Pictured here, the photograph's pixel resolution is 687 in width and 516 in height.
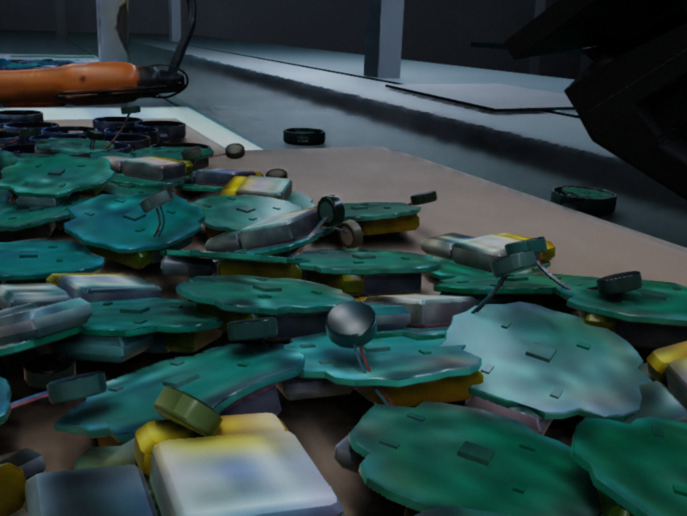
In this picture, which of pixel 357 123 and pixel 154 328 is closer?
pixel 154 328

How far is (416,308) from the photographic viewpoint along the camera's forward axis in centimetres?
10.9

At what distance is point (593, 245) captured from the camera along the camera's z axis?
18.1 cm

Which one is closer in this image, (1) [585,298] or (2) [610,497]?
(2) [610,497]

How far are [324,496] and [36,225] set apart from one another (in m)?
0.12

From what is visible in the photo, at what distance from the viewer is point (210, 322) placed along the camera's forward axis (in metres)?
0.10

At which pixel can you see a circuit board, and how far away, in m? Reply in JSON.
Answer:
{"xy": [46, 191], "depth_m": 0.169}

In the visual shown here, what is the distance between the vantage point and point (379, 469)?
0.07 metres

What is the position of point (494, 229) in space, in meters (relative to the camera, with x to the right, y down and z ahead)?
(0.037, -0.007, 0.192)

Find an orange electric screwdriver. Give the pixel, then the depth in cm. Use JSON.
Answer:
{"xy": [42, 85], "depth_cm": 70.0}

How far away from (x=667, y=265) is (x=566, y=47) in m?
0.10

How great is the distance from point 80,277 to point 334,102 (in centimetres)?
77.5

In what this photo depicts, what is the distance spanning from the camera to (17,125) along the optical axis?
1.481ft

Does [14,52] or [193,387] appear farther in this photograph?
[14,52]

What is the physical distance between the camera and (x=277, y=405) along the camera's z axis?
83 millimetres

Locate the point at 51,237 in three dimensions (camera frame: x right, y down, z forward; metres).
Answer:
(-0.064, -0.004, 0.170)

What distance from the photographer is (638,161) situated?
225 millimetres

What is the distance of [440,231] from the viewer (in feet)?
0.61

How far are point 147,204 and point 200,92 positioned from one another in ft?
2.78
